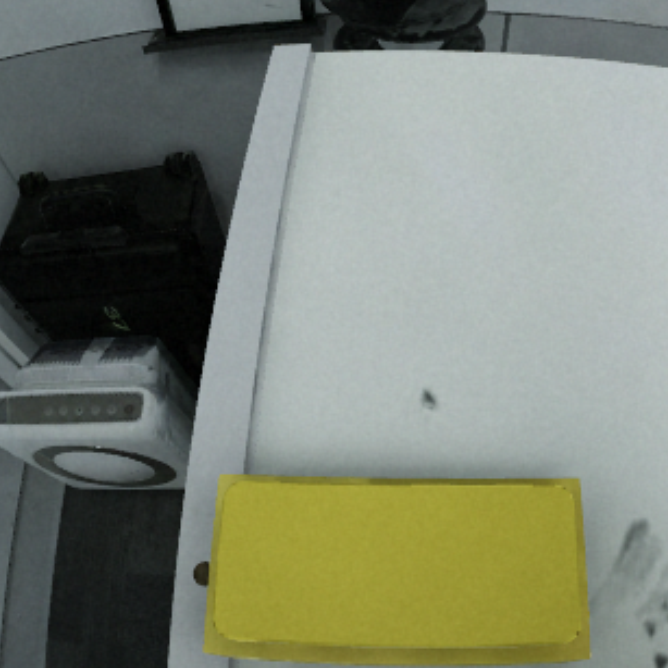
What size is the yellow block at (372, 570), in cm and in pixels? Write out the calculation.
Real size: about 6.1 cm
Endpoints: (208, 568), (587, 574)
Size in the image = sqrt((587 - 208)^2 + (574 - 568)^2) = 379 px
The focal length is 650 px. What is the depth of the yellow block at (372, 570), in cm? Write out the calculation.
Depth = focal length * real size / size in the image = 650 * 6.1 / 379 = 10.5 cm
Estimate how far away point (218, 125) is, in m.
1.205
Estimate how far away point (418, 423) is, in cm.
13.7
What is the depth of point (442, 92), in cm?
18.5
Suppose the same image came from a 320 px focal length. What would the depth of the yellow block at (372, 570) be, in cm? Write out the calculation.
Depth = focal length * real size / size in the image = 320 * 6.1 / 379 = 5.2 cm
